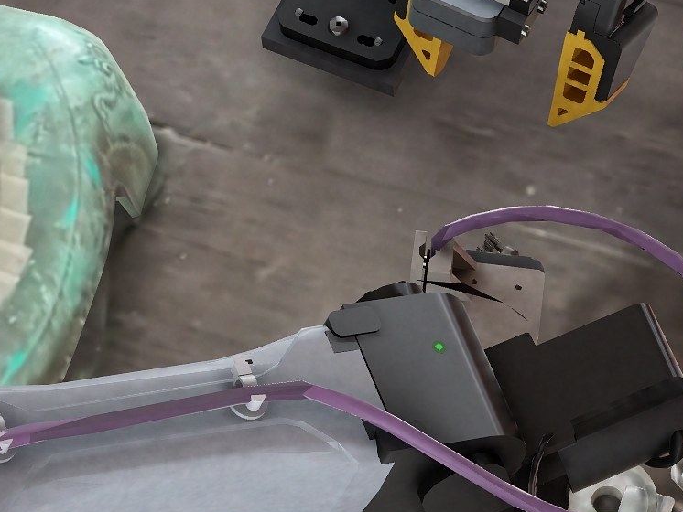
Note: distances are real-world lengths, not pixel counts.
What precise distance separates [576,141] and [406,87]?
0.331ft

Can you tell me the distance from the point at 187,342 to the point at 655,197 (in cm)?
26.7

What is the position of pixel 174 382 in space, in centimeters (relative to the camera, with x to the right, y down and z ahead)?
(-6.2, 4.7, 109.9)

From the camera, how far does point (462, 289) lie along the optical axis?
3.895 feet

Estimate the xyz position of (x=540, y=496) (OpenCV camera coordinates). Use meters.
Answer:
(0.087, 0.106, 1.313)

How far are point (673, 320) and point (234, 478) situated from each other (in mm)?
542

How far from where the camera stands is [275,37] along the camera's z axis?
164.2 centimetres

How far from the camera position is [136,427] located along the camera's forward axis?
1080 millimetres

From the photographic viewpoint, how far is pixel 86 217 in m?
1.518

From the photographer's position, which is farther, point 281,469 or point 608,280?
point 608,280

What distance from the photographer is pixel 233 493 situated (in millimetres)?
1109

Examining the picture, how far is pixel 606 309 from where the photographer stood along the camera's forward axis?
1599mm

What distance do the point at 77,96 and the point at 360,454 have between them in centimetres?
47.0

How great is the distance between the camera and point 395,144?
5.423 feet

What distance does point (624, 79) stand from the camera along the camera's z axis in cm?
138.9

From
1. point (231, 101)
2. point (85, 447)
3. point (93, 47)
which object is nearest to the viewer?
point (85, 447)

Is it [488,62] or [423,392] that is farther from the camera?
[488,62]

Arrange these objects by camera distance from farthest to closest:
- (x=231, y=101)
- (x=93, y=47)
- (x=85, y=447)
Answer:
(x=231, y=101)
(x=93, y=47)
(x=85, y=447)

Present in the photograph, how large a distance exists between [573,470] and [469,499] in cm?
6.7

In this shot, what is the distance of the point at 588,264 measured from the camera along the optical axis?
1.613 meters

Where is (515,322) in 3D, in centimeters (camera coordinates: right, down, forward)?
(7.7, 2.9, 131.5)

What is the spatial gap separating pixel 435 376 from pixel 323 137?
53.3 cm

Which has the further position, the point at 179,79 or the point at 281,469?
the point at 179,79
